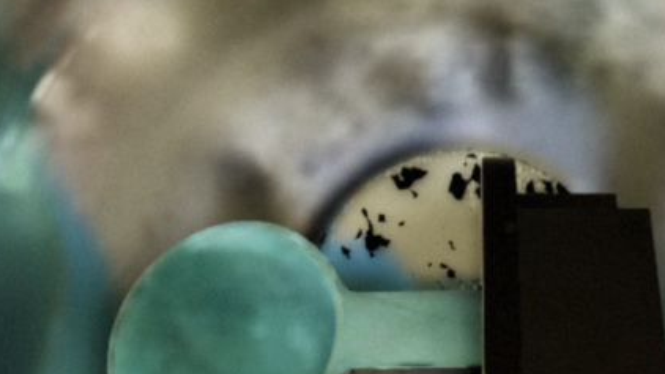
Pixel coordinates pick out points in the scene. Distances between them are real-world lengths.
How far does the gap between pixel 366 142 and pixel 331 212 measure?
33 millimetres

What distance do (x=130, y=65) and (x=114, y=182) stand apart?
1.46 inches

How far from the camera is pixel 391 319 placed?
0.563ft

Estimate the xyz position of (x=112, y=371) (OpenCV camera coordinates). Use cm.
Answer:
(-6.0, 5.5, 19.5)

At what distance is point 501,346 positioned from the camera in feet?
0.46

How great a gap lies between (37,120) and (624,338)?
15.7 cm

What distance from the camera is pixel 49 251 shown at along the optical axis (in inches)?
7.74

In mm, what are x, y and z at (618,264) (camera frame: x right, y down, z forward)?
(74, 19, 144)

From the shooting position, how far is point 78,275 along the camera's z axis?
20.6cm

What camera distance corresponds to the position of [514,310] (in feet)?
0.47

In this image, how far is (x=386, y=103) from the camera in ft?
0.82

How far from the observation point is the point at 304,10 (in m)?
0.21

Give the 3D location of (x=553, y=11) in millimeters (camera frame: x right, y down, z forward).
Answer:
(76, -59, 205)

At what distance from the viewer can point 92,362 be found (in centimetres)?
20.7

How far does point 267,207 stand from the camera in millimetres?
256
